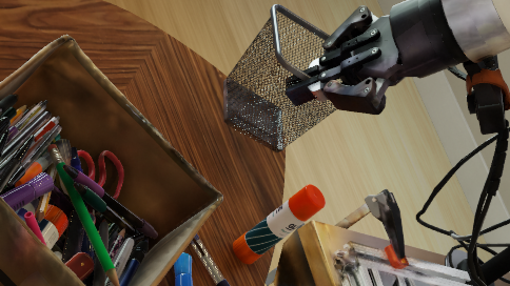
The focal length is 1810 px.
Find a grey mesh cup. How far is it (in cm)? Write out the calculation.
Position in the image: (259, 117)
Edge pixels: (251, 138), (321, 30)
Size in the image = √((321 - 251)² + (138 - 30)²) = 129 px
True size ≈ 13.1 cm
Depth = focal length · true size / size in the image = 1810 · 13.1 / 129 = 183.8 cm
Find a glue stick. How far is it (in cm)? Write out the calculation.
Position in the image: (271, 229)
Edge pixels: (258, 223), (275, 244)
Size in the image = √((275 - 258)² + (244 - 223)²) = 27 px
True size ≈ 2.7 cm
Depth = focal length · true size / size in the image = 1810 · 2.7 / 27 = 181.0 cm
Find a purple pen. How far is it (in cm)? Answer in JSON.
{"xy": [134, 219], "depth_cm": 158.0}
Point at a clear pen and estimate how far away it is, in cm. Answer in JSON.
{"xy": [16, 174], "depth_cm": 146.4}
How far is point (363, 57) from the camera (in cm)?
170.3
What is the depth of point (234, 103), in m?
1.783
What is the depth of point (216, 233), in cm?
175.1
